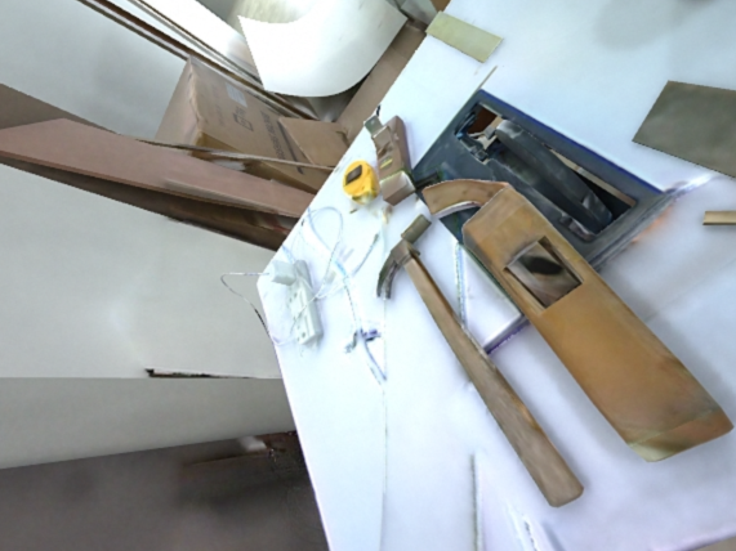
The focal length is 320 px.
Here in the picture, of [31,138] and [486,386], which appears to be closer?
[486,386]

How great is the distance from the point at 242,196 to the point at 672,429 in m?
1.083

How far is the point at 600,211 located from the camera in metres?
0.292

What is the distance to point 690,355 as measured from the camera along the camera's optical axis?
0.221 metres

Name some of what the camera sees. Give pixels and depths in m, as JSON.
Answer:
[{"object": "small brown block plane", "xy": [395, 137], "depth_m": 0.452}, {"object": "brown wooden hand plane", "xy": [588, 326], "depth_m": 0.223}, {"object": "white power strip", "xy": [311, 328], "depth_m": 0.498}, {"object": "yellow tape measure", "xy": [360, 191], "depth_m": 0.477}, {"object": "plug", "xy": [288, 270], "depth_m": 0.549}]

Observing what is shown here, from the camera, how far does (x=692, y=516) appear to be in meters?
0.201

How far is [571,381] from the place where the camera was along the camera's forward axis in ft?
0.870

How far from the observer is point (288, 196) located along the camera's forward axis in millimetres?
1195

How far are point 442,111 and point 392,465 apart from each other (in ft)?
1.492

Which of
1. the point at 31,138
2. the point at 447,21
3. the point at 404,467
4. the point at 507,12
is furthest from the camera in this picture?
the point at 31,138

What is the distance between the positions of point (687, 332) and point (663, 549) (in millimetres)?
148

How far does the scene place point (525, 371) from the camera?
0.957 feet

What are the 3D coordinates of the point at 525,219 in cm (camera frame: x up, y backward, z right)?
(4.7, -27.3, 13.4)

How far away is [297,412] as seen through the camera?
1.658ft

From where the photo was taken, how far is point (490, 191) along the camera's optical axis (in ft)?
1.136

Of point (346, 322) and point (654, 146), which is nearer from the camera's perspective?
point (654, 146)

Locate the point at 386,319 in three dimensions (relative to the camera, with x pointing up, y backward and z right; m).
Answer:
(-0.060, -0.423, 0.025)

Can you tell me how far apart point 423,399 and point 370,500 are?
14.2 centimetres
